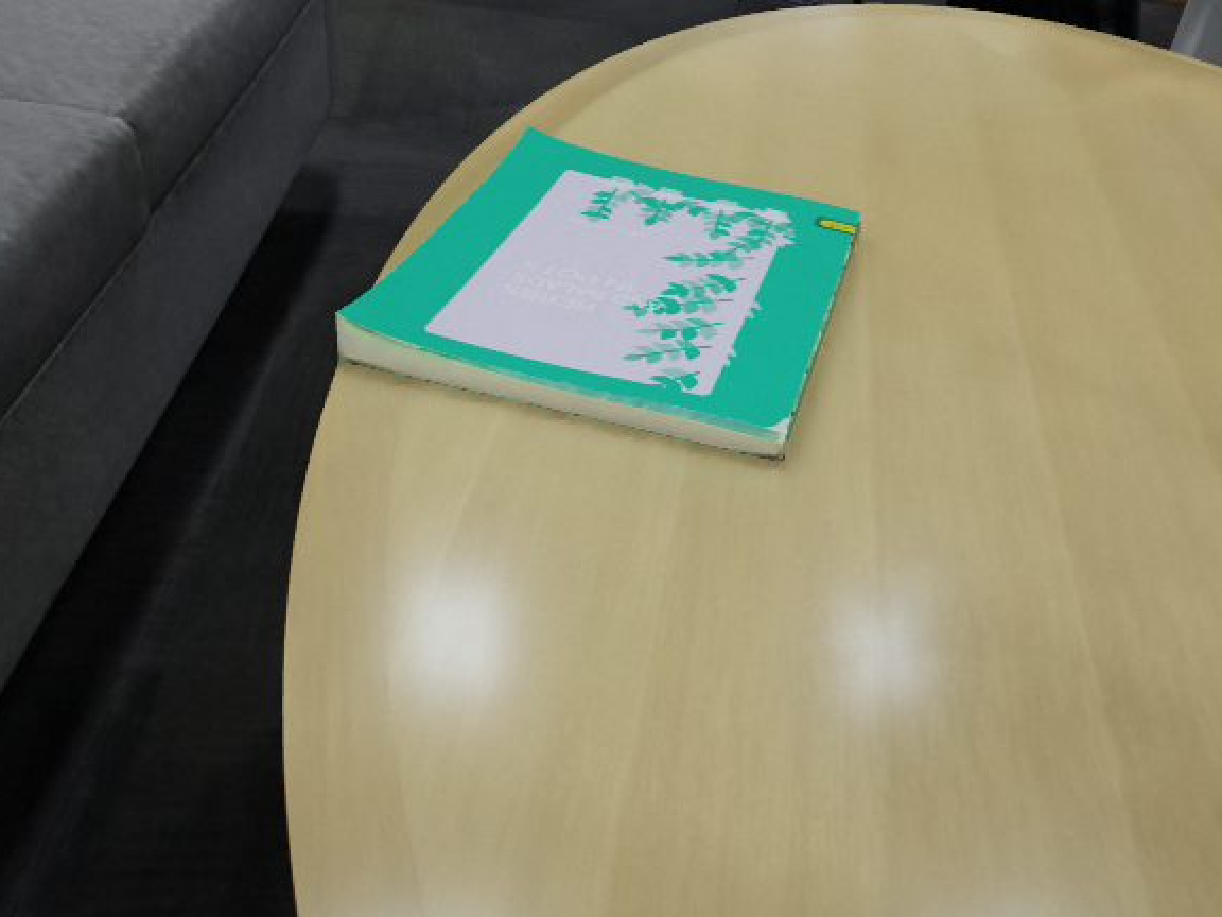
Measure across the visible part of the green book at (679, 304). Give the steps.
Physical size ≈ 19.3 cm
Endpoints: (424, 241), (825, 341)
Size in pixels = √((825 - 424)² + (341 - 241)²) = 413 px
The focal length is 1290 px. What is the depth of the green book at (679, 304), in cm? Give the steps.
Distance = focal length × physical size / size in pixels = 1290 × 19.3 / 413 = 60.3 cm
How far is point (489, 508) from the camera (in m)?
0.471
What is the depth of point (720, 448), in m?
0.521
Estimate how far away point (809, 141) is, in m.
0.812
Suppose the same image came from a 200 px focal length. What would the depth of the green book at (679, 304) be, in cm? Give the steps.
Distance = focal length × physical size / size in pixels = 200 × 19.3 / 413 = 9.3 cm
